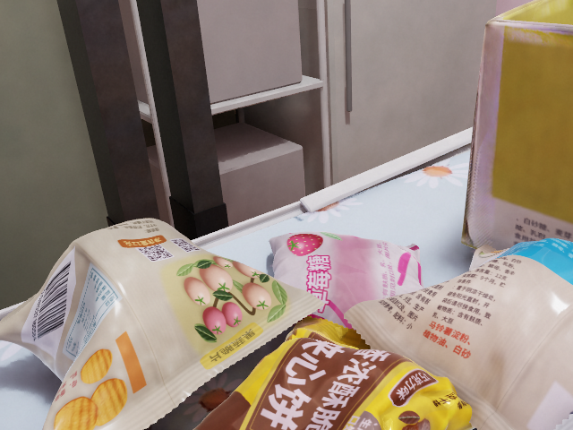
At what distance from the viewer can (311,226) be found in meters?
0.36

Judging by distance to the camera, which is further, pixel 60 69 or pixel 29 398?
pixel 60 69

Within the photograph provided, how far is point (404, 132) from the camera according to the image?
4.928 feet

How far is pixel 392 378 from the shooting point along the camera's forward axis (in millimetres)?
170

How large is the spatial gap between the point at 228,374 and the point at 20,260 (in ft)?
4.43

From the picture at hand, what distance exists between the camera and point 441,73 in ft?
4.96

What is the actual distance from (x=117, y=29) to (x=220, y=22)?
519mm

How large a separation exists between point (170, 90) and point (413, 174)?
37.8 centimetres

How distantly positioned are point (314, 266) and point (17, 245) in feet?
4.36

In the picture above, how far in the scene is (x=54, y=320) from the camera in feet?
0.70

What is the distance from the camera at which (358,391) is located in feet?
0.54

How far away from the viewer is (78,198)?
4.771 feet

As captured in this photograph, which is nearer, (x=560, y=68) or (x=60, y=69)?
(x=560, y=68)

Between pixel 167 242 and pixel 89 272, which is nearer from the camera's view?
pixel 89 272

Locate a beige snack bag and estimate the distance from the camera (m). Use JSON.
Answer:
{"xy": [128, 289], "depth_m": 0.192}

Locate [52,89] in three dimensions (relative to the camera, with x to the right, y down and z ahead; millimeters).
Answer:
(-560, -301, 1328)

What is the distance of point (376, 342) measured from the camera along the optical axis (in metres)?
0.21

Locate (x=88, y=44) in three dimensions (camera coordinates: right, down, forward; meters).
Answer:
(-0.215, -0.185, 0.600)
